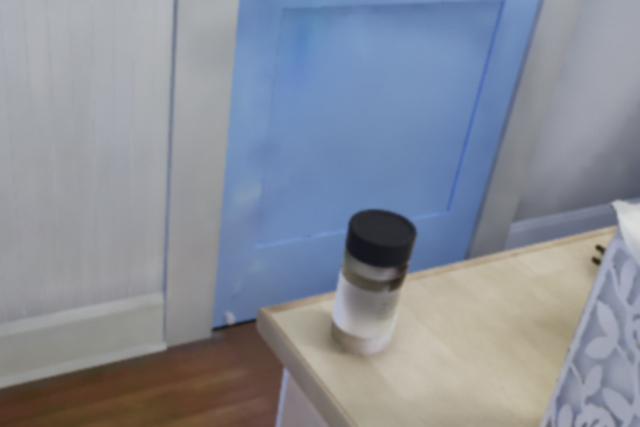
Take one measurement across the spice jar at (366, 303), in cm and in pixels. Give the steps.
Physical size: about 4.4 cm
Opposite edges: (335, 297), (397, 310)
Apparent size = sqrt((397 - 335)^2 + (310 - 297)^2) = 63 px
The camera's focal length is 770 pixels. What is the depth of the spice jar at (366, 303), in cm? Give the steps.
Distance = focal length * physical size / apparent size = 770 * 4.4 / 63 = 53.8 cm
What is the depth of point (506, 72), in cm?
193.1
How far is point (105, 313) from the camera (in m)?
1.772
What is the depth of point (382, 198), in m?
1.992
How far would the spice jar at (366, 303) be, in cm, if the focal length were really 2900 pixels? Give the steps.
Distance = focal length * physical size / apparent size = 2900 * 4.4 / 63 = 202.5 cm
